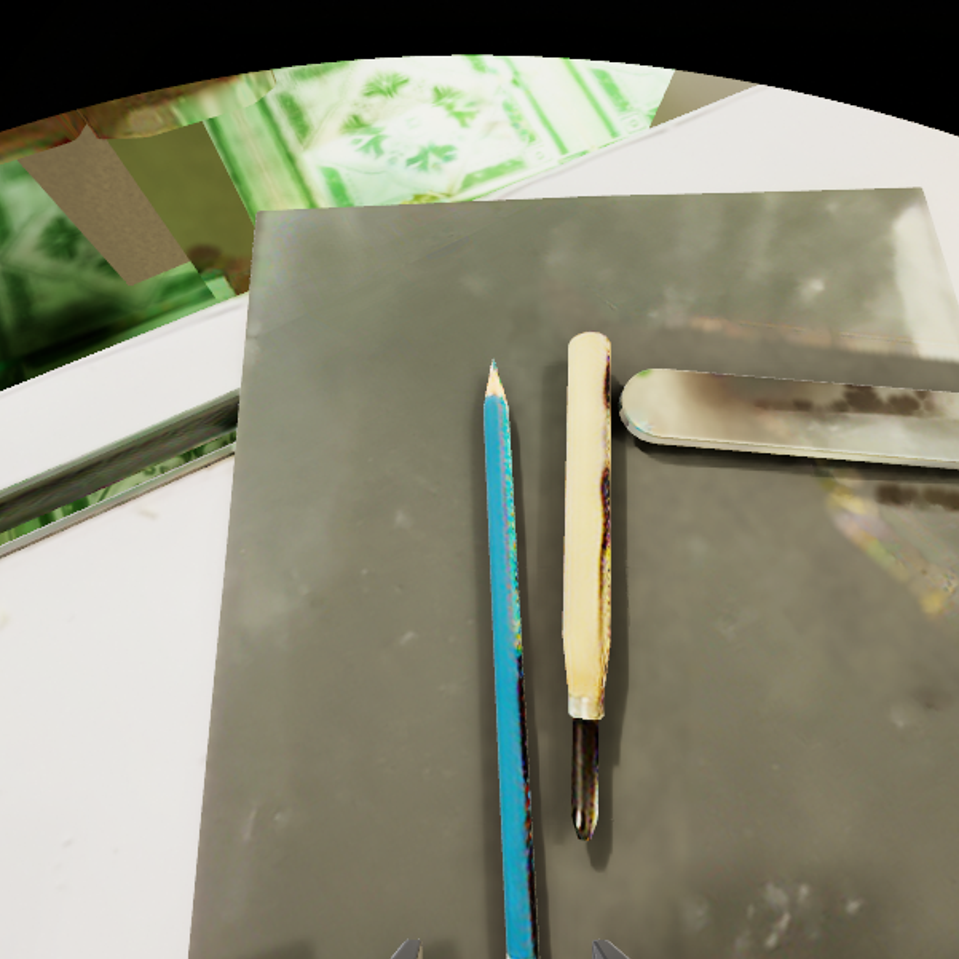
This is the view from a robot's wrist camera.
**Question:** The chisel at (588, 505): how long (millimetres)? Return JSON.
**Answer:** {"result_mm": 136}

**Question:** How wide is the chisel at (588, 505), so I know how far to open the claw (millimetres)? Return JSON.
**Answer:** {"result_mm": 12}

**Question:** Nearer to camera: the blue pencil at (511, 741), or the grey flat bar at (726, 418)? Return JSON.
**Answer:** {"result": "blue pencil"}

